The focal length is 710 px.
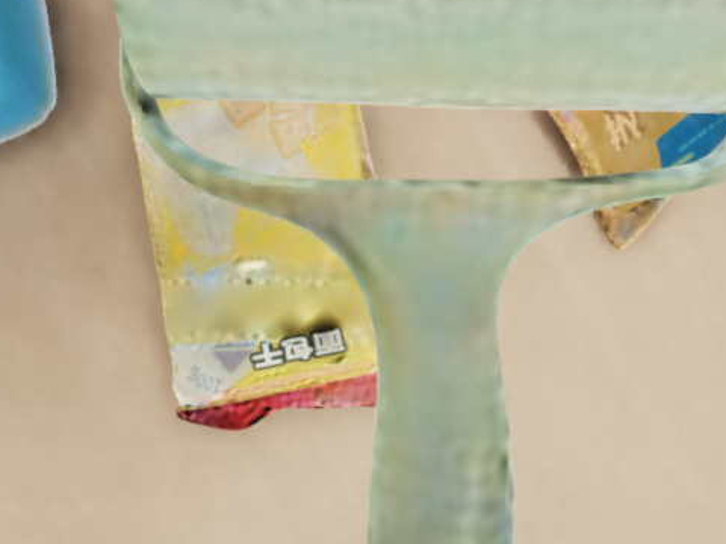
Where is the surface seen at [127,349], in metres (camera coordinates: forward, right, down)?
(0.356, -0.117, 0.038)

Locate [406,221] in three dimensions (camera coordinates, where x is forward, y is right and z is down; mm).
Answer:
(120, 7, -9)

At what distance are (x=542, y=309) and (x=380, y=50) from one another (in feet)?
0.869

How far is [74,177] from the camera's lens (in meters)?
0.359

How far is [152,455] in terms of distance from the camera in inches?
13.97

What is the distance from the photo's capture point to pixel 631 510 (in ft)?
1.143

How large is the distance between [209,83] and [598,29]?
2.42 inches

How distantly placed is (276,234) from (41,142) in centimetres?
14.2

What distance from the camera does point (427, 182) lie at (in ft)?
0.398

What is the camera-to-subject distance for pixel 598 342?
1.150 feet

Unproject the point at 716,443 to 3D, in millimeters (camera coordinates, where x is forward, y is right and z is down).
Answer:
(348, 172, 83)

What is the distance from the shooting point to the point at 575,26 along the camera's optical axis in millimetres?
102

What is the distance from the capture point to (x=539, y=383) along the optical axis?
1.151 feet

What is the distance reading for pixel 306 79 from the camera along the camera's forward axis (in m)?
0.113

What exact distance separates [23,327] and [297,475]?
0.155 meters

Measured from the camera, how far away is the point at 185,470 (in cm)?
35.4

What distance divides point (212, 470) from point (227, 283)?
0.101 meters
